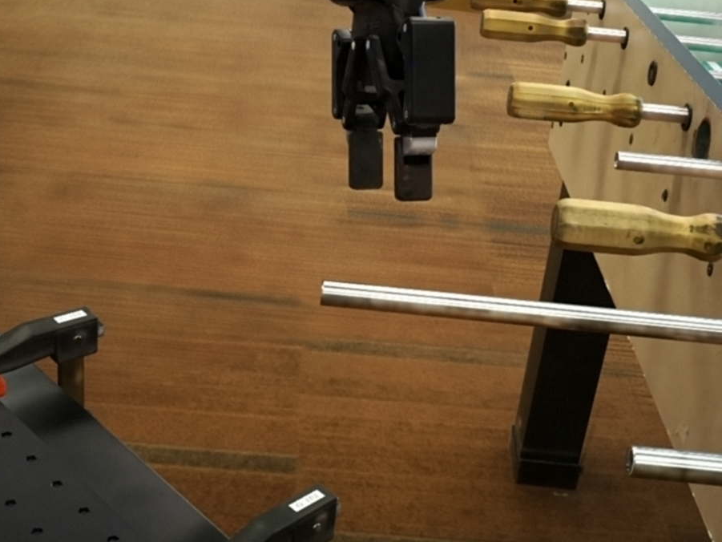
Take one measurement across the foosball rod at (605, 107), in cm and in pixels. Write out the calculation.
Physical span: about 17.6 cm
Edge pixels: (507, 98), (688, 115)
Span in the image = sqrt((688 - 507)^2 + (115 - 98)^2) = 182 px
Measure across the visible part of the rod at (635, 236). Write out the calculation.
Physical span: about 3.7 cm
Edge pixels: (634, 255), (639, 205)
Span in the image = sqrt((639 - 634)^2 + (255 - 205)^2) = 50 px
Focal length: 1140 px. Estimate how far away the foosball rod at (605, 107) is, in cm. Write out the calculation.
Depth = focal length * physical span / span in the image = 1140 * 17.6 / 182 = 110.2 cm
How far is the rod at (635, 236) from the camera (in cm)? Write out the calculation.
Depth = focal length * physical span / span in the image = 1140 * 3.7 / 50 = 84.4 cm
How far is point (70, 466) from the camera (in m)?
0.601
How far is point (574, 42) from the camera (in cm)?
136.7
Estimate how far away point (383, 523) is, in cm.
180.5
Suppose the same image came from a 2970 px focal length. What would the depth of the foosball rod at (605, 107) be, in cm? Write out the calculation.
Depth = focal length * physical span / span in the image = 2970 * 17.6 / 182 = 287.2 cm
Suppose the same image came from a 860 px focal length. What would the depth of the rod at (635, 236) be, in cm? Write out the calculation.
Depth = focal length * physical span / span in the image = 860 * 3.7 / 50 = 63.6 cm
